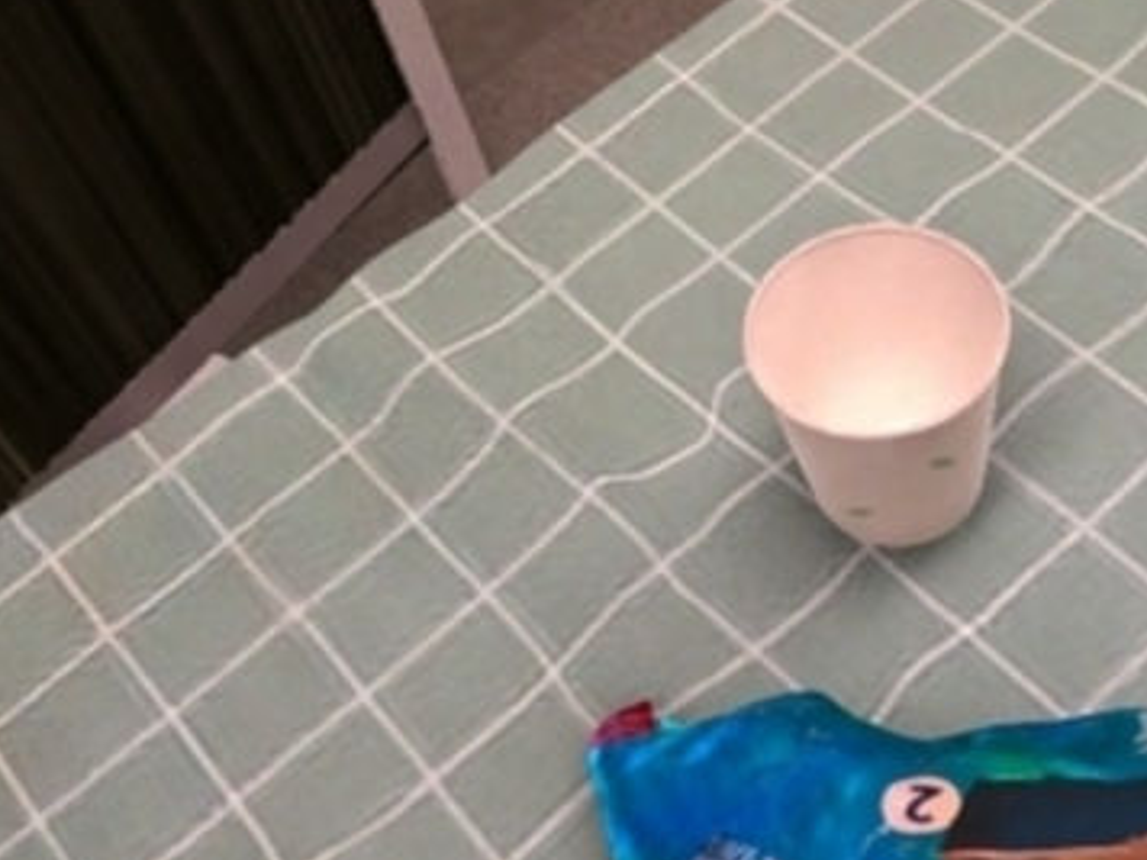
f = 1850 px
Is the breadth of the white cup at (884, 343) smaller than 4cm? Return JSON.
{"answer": false}

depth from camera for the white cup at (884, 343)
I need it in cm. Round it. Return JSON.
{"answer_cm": 56}

